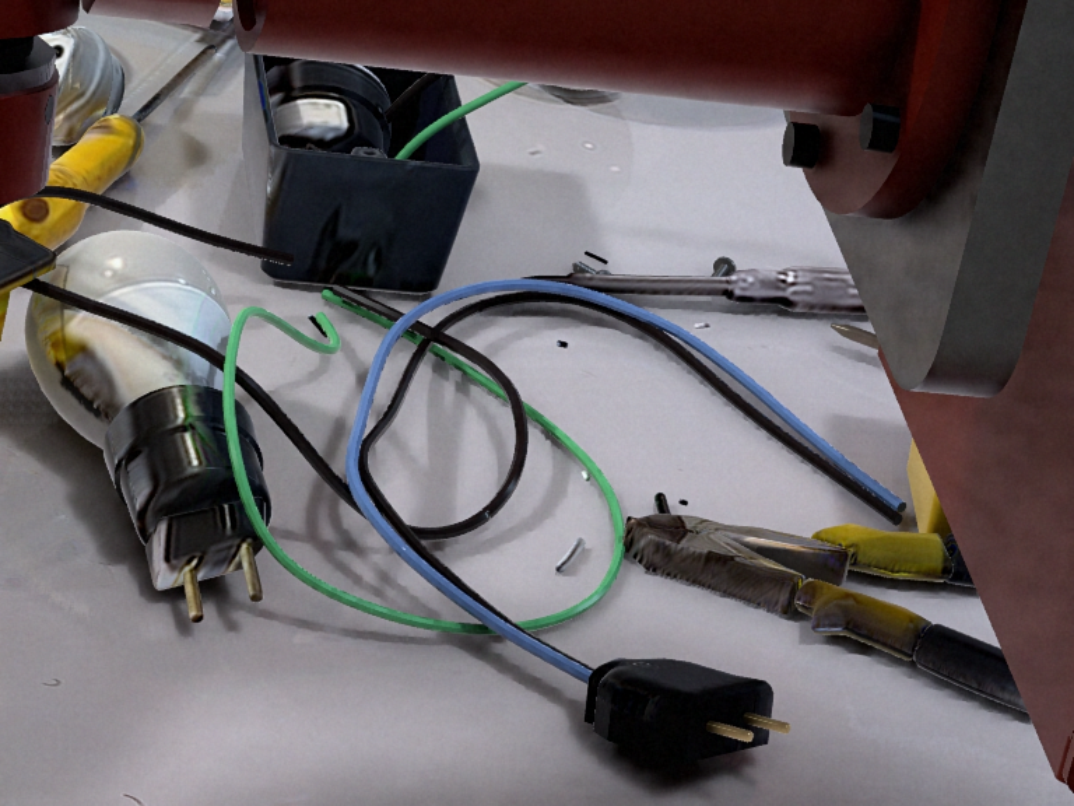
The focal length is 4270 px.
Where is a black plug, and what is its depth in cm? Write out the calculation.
Position in the image: (667, 715)
Opposite edges: (587, 688), (768, 733)
Size in pixels = sqrt((768 - 587)^2 + (733 - 688)^2) = 187 px
Actual size ≈ 5.0 cm
Depth = focal length * actual size / size in pixels = 4270 * 5.0 / 187 = 114.2 cm
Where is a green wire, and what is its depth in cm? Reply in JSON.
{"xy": [346, 599], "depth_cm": 116.1}
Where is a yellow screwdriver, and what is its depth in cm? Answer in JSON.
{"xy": [101, 165], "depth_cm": 135.6}
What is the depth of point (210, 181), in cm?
139.6
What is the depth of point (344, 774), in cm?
111.0
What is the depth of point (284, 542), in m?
1.206
